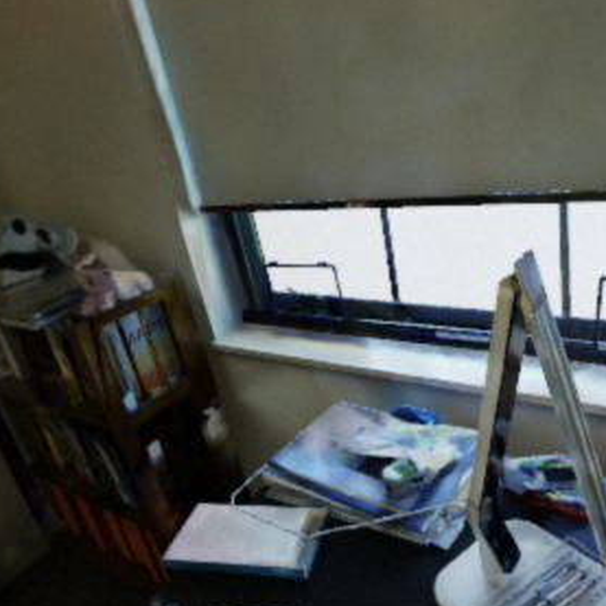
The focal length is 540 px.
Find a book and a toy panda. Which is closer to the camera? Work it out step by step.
Book: pixel (44, 311), depth ≈ 110.7 cm
Toy panda: pixel (5, 239), depth ≈ 128.5 cm
Compare the depths: 110.7 < 128.5
Closer: book
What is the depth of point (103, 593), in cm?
166.3
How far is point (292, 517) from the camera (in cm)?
79.1
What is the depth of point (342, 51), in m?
0.941
